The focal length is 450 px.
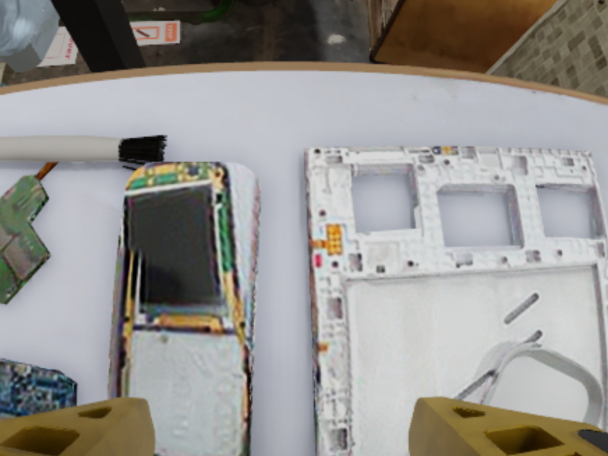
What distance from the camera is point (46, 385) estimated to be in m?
0.134

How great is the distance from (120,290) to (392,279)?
93 millimetres

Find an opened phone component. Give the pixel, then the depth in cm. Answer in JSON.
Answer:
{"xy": [205, 419], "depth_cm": 13.1}

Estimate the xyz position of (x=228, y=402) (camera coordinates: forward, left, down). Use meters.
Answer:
(0.133, 0.024, 0.055)

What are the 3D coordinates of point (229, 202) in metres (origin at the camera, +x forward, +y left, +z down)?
(0.153, 0.026, -0.009)

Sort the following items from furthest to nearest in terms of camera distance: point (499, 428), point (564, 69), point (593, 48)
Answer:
point (564, 69) > point (593, 48) > point (499, 428)

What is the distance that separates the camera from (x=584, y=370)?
0.138m

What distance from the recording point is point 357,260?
14.9 cm

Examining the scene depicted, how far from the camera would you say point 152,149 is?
6.21 inches

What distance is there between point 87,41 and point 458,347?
1.329ft

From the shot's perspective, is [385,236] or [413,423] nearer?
[413,423]

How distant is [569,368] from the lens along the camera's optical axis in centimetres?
14.1

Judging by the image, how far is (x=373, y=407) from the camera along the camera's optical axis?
0.453 ft

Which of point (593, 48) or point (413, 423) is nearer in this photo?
point (413, 423)

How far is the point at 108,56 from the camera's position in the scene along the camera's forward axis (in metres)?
0.393

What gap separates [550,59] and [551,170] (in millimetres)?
390

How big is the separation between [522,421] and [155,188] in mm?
134

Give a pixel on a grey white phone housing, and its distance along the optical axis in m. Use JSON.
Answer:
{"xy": [596, 409], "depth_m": 0.136}

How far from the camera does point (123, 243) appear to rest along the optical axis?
147mm
